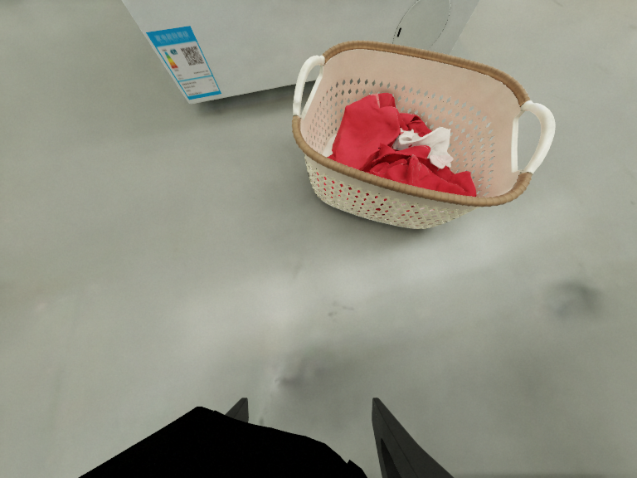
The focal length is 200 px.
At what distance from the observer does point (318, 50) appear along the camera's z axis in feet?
1.265

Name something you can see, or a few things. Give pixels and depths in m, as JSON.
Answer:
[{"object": "laundry basket", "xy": [386, 58], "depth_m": 0.306}]

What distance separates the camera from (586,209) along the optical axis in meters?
0.388

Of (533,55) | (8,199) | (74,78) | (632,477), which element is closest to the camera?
(632,477)

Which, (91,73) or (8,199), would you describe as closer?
(8,199)

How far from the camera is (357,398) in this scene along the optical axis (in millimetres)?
291

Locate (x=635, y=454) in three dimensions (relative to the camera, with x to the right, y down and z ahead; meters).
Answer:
(0.435, 0.295, 0.275)

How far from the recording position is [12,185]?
0.390m

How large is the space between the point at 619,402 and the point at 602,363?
4.9 cm

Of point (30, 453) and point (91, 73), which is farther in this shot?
point (91, 73)

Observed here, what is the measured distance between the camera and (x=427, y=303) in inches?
13.08

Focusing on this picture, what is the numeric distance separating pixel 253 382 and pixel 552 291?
1.672 feet

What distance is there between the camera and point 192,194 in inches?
15.29

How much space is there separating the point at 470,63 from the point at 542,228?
12.58 inches

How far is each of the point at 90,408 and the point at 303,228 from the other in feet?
1.318

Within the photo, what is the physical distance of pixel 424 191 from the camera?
0.220 metres

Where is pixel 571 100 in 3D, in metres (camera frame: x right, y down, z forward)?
(0.597, -0.326, 0.475)

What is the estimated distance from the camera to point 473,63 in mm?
283
